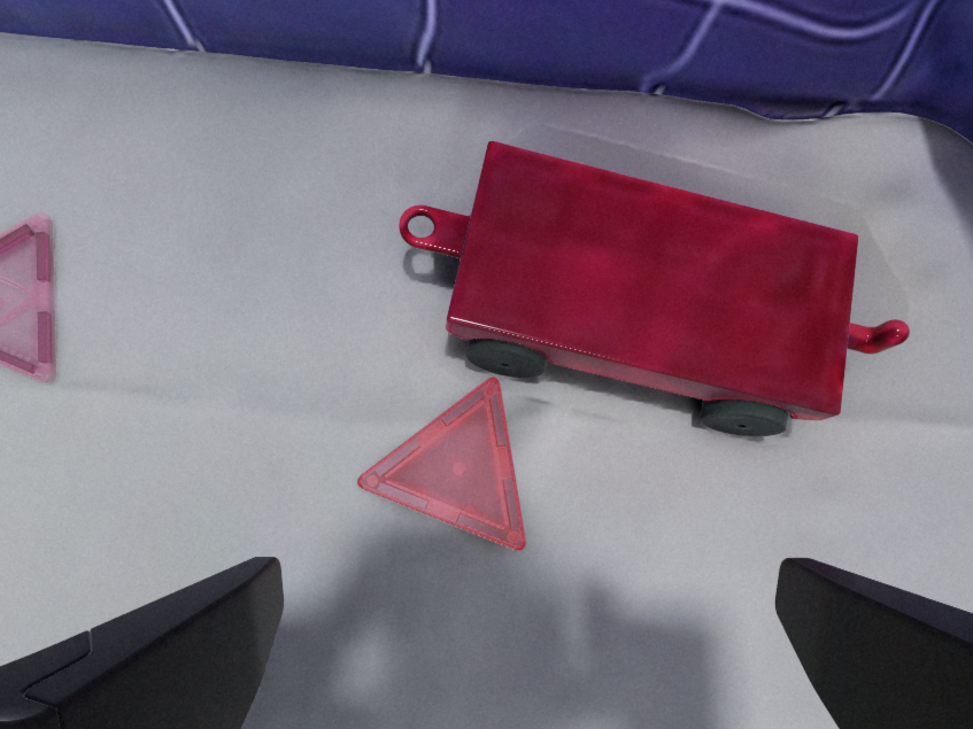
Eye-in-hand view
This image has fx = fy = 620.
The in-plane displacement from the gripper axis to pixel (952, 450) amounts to 20.6 centimetres right and 2.6 centimetres down.
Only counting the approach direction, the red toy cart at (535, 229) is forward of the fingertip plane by 14.8 centimetres.
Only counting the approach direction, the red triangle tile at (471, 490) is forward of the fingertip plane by 13.7 centimetres.
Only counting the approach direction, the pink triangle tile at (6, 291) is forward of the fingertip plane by 15.3 centimetres.
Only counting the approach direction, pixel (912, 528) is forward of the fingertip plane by 15.4 centimetres.
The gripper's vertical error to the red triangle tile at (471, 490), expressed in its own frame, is 3.3 centimetres down.
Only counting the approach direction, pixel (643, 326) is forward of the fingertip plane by 13.6 centimetres.
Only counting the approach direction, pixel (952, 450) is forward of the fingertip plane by 17.1 centimetres.
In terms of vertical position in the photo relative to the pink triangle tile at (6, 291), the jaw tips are further down.
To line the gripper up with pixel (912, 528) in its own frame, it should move 18.2 centimetres right and 5.6 centimetres down.
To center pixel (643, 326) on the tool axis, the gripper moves 5.4 centimetres right and 3.2 centimetres up.
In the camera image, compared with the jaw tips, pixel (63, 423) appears higher.
